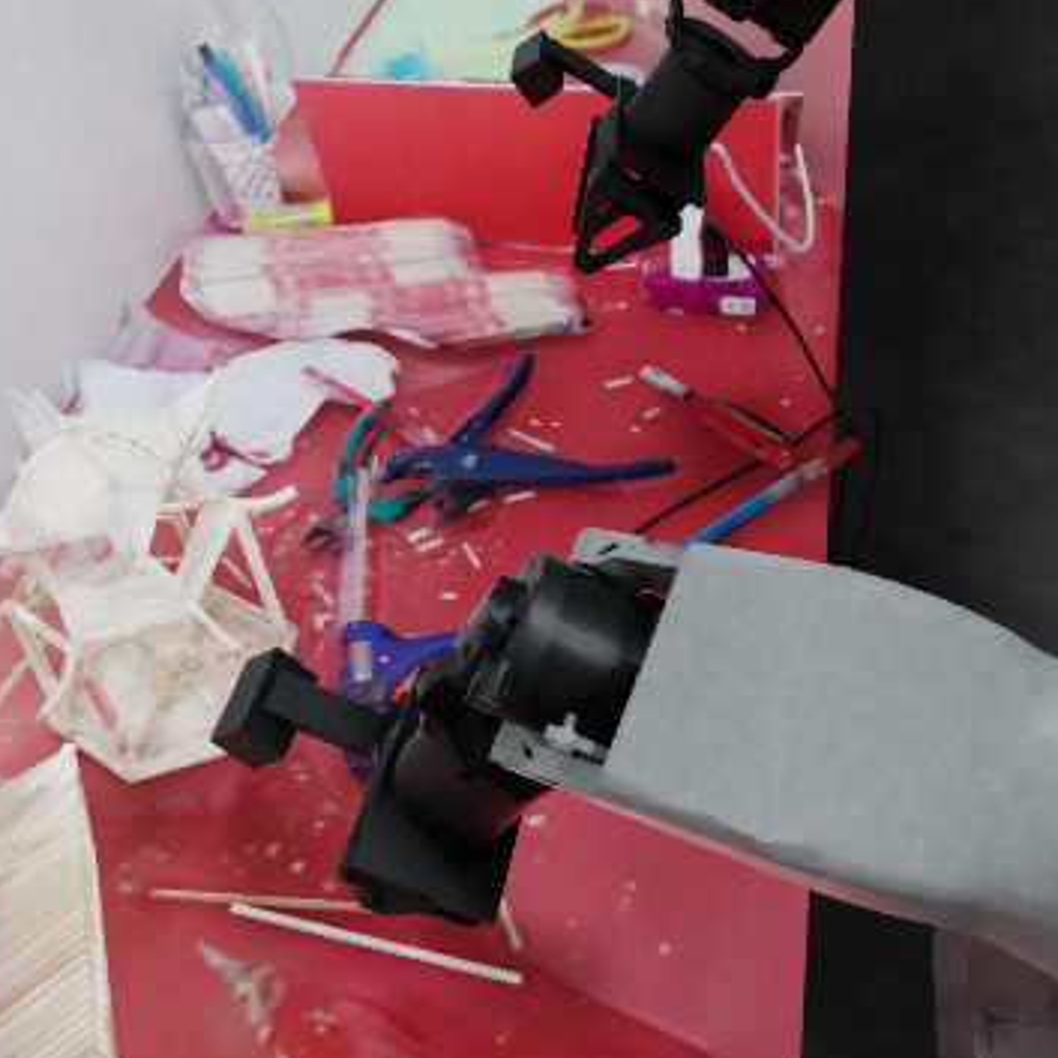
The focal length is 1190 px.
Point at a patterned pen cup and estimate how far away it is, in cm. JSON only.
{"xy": [241, 181], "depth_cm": 107.4}
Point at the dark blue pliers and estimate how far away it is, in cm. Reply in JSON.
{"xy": [517, 469], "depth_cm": 83.5}
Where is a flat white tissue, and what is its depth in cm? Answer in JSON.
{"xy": [262, 421], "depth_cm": 90.0}
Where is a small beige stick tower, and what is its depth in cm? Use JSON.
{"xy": [142, 666], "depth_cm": 74.6}
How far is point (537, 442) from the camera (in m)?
0.874
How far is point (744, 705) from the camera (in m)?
0.362
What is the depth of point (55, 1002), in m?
0.434
